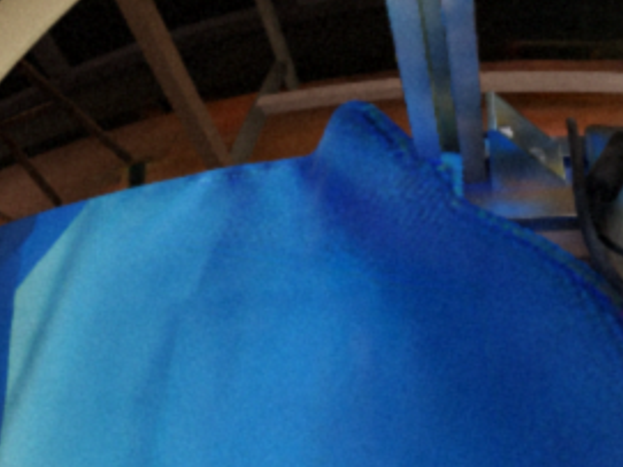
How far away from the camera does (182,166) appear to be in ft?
5.554

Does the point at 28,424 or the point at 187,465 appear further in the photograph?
the point at 28,424

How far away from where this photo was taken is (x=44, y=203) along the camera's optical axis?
191.0cm

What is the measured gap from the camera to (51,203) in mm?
1886

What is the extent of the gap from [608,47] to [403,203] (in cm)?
156.3

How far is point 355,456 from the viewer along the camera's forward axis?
0.167 metres

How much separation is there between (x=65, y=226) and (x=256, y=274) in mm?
165

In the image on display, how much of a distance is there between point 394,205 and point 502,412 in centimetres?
9.9

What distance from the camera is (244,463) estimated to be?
186 mm

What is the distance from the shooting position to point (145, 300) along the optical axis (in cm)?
26.0

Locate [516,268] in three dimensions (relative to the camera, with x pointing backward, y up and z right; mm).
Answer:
(-197, -12, 78)

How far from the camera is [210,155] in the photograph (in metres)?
1.274

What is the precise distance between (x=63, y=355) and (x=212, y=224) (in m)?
0.101

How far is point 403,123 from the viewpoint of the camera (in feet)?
4.865

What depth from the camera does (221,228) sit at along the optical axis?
0.898 ft

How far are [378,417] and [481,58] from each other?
1.603m

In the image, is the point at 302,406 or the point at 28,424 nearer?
the point at 302,406

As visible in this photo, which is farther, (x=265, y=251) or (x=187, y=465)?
(x=265, y=251)

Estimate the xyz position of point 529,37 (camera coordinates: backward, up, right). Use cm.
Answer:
(-152.2, 63.0, 62.0)

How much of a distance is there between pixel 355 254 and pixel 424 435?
3.14 inches

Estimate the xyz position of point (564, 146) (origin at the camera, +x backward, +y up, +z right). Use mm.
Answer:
(-242, 46, 118)
